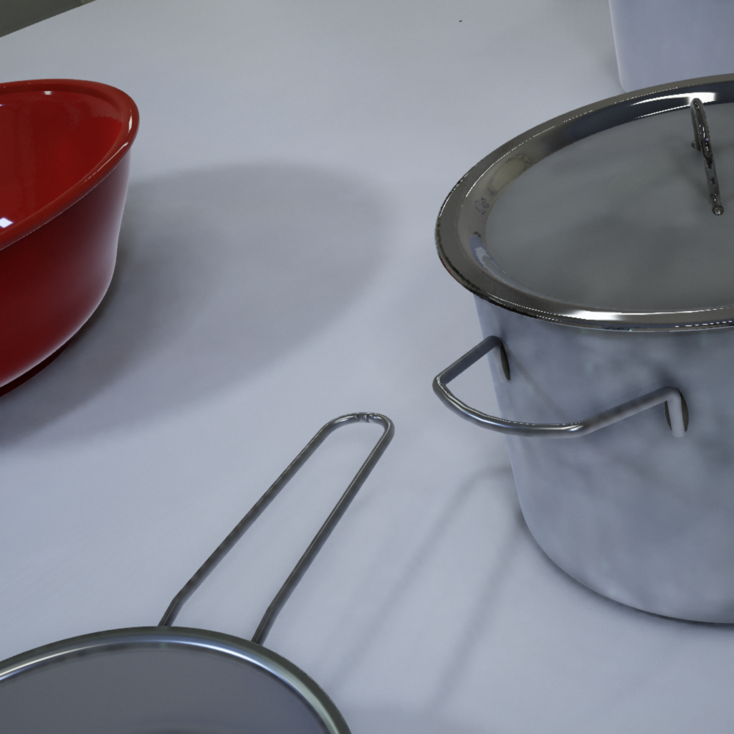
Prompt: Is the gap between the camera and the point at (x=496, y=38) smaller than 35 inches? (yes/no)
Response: yes

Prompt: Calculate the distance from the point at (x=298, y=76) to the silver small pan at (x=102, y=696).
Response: Around 14.7 inches.

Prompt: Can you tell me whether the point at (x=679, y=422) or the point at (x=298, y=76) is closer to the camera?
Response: It's the point at (x=679, y=422).

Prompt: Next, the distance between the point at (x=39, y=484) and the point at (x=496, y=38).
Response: Around 11.8 inches, point to point.

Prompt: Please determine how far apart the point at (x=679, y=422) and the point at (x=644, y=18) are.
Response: Estimated: 9.9 inches.

